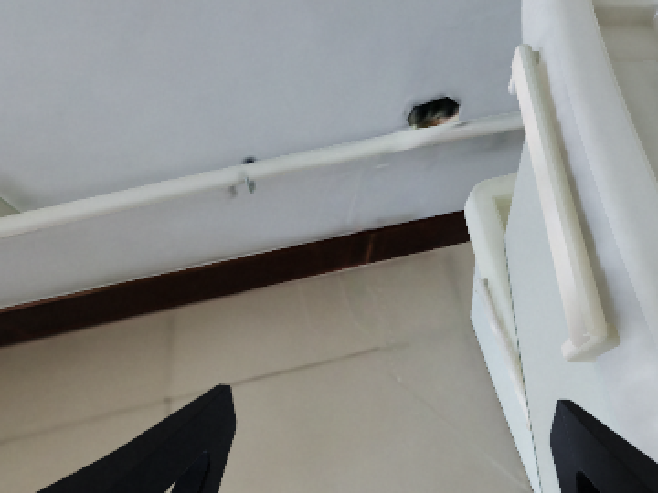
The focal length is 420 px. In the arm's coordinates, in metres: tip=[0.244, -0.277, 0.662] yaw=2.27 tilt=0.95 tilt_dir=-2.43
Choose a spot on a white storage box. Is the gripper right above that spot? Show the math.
White storage box: pixel (576, 324)
Spot straight below the gripper: (394, 485)
Gap right in the picture ≈ 0.064 m
Gap up in the picture ≈ 0.037 m
Picture right, in the arm's axes = (cos(yaw), sin(yaw)) = (cos(2.27), sin(2.27)) = (-0.644, 0.765)
Picture up, in the arm's axes = (-sin(yaw), cos(yaw)) = (-0.765, -0.644)
Move = gap right * picture right + gap up * picture up = 0.064 * (-0.644, 0.765) + 0.037 * (-0.765, -0.644) = (-0.070, 0.025) m
New position = tip + move = (0.244, -0.277) + (-0.070, 0.025) = (0.174, -0.252) m
Distance to move = sqrt((-0.070)^2 + 0.025^2) = 0.074 m
Lined up (within 0.02 m)? 0.074 >= 0.02, so no
